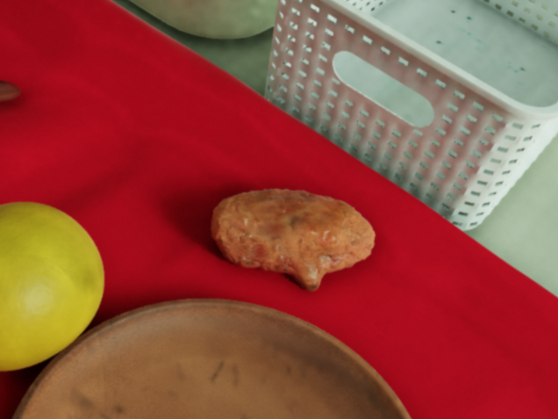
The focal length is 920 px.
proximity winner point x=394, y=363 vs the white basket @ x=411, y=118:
point x=394, y=363
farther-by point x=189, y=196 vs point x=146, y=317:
67 mm
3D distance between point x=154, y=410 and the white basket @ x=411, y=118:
231 mm
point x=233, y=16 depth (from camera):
494 mm
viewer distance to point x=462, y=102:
394 mm
